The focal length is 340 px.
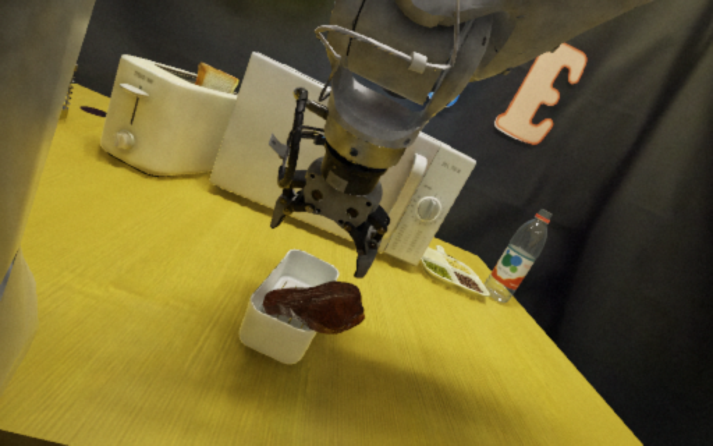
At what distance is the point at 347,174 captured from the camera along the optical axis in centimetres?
29.9

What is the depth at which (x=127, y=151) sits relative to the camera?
549mm

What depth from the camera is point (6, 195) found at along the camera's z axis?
63 millimetres

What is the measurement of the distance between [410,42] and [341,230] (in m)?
0.458

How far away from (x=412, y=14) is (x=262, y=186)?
463 millimetres

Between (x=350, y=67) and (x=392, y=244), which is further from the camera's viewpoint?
(x=392, y=244)

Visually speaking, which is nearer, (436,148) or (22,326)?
(22,326)

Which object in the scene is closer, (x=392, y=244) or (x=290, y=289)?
(x=290, y=289)

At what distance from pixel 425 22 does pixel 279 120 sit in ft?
1.354

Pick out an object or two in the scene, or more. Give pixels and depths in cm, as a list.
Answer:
- toast slice [229,81]: 66.0 cm
- clear water bottle [506,269]: 75.0 cm
- white divided plate [436,258]: 83.7 cm

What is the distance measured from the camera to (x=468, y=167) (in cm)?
62.2

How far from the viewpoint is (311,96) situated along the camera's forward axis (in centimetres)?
56.5

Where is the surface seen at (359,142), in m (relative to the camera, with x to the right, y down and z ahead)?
(0.003, -0.064, 0.270)

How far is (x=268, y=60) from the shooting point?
1.782 feet

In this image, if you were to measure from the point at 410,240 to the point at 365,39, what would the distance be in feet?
1.691

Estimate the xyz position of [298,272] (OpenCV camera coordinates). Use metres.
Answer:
(-0.078, 0.067, 0.462)

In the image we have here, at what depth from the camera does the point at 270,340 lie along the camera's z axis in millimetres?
318

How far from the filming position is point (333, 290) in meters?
0.357
